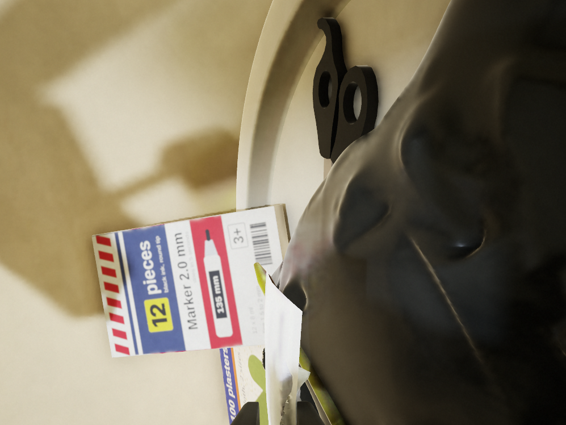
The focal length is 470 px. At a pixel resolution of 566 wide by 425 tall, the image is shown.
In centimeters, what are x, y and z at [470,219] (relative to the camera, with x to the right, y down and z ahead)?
(4.6, 0.2, 11.6)

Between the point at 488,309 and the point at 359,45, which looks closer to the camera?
the point at 488,309

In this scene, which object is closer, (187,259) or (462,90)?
(462,90)

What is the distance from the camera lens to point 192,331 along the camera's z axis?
1.096 feet

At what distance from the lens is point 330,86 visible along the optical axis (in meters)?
0.25

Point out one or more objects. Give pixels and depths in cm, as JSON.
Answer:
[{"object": "yellow-green stick", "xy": [313, 377], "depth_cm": 18.9}, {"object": "black scissors", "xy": [334, 128], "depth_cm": 24.6}]

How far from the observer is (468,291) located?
113mm

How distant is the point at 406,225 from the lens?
0.13m

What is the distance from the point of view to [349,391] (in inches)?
6.57

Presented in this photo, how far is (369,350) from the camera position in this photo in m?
0.15

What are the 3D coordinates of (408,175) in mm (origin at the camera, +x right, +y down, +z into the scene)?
(33, -10, 125)

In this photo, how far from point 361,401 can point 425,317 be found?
51 millimetres

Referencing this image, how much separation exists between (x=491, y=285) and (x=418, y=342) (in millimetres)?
30

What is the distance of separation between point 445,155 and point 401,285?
0.04 meters

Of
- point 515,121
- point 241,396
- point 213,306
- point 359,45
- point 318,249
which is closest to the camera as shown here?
point 515,121

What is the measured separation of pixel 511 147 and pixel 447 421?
0.07 meters

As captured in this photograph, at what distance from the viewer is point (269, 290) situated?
128 millimetres

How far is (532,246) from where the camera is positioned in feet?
0.33
